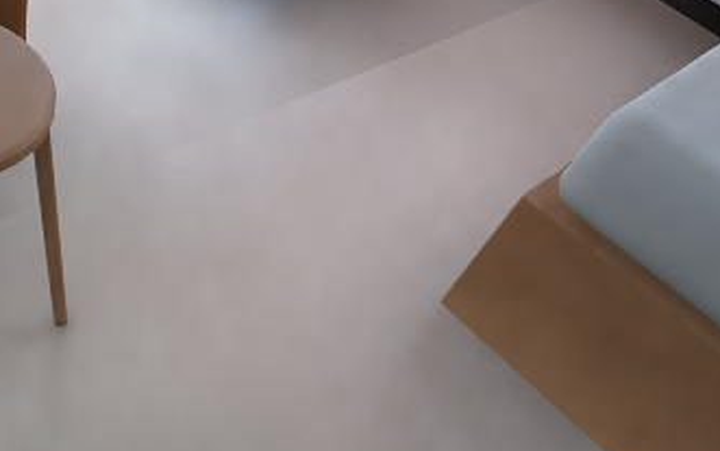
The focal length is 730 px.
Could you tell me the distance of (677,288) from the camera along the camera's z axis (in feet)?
4.136

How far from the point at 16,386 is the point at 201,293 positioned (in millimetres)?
380

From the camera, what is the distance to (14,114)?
0.804 metres

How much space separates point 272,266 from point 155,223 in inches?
9.58

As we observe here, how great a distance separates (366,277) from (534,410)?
39.4cm

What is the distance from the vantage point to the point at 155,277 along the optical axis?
128.7 centimetres

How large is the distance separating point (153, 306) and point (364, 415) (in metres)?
0.413

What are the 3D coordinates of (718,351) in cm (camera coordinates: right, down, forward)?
(53.1, 19.8, 123.2)

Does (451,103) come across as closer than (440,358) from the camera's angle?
No

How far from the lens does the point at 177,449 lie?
1074 millimetres

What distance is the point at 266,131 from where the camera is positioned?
1.698 m

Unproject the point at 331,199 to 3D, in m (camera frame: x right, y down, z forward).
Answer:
(-0.066, -0.054, 1.619)

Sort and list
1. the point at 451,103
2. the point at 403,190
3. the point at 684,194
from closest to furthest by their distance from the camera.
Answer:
the point at 684,194
the point at 403,190
the point at 451,103

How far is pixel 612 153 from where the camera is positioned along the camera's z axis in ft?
4.068

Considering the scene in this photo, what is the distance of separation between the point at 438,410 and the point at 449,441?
0.195ft

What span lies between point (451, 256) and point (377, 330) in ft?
1.002

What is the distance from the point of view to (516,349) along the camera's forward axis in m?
1.450

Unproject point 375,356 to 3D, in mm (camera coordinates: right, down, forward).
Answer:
(26, 241, 1361)

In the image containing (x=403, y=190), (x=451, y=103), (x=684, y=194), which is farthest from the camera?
(x=451, y=103)

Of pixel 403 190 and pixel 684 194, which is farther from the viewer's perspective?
pixel 403 190

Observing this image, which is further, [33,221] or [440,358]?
[440,358]

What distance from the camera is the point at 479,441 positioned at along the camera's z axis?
4.330ft

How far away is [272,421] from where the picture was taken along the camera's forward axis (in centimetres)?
117.9
